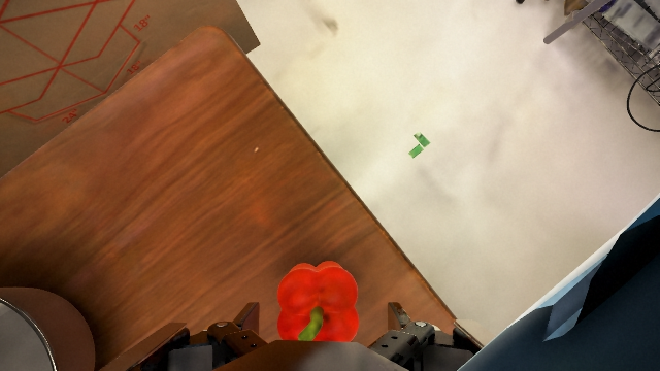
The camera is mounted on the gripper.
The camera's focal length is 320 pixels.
Roughly how much farther back than the surface at (270, 266) is the surface at (410, 221) (cm)?
76.3cm
Now find how far the surface at (270, 266) is from the red bell pepper at (311, 318). In cm, please.
7.4cm
How do the red bell pepper at (311, 318) and the surface at (176, 155) compare, which is closer to the camera?
the red bell pepper at (311, 318)
How much distance separates the camera from the surface at (417, 32) (cm)?
102.0cm
am i right that the surface at (481, 158) is further from camera than the surface at (261, 162)
True or false?
true
How far is the surface at (290, 80) from me, looking through this camera (cm)?
100.9cm
Please determine how far apart the surface at (410, 221) and the surface at (417, 32) are. In cm, please.
59.3cm
